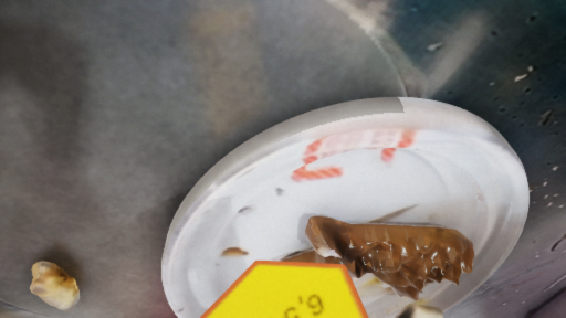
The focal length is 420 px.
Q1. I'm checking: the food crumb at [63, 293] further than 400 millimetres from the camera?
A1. No

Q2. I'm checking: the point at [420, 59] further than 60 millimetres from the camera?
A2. Yes

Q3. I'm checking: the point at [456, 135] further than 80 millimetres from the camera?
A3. Yes

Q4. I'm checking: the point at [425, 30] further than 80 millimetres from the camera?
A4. Yes

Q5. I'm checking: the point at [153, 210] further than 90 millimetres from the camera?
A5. Yes

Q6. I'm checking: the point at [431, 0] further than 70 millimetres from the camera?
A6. Yes

